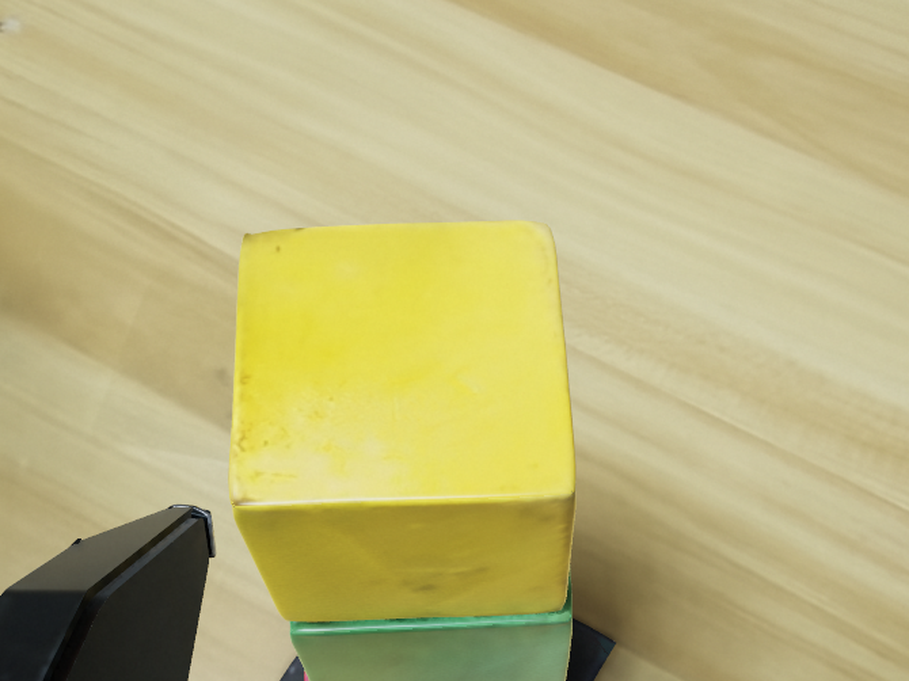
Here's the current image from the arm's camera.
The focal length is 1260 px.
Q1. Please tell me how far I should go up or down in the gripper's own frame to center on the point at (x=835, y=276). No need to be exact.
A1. You'd move 0.05 metres down.

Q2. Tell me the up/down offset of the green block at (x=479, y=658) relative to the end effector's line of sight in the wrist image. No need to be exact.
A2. Go 0.05 metres down.

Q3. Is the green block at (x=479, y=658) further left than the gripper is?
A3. yes

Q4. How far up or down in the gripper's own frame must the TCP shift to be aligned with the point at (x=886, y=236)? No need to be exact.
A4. Move 0.04 metres down.

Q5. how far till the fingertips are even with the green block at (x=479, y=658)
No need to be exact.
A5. It's 0.04 metres.

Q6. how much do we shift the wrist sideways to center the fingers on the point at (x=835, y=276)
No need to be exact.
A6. 0.06 metres right or so.

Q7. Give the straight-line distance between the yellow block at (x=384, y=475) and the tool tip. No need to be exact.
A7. Roughly 0.03 metres.

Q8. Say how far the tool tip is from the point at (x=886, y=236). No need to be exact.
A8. It's 0.20 metres.

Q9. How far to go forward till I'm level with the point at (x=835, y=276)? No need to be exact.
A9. Looks like 0.17 metres.

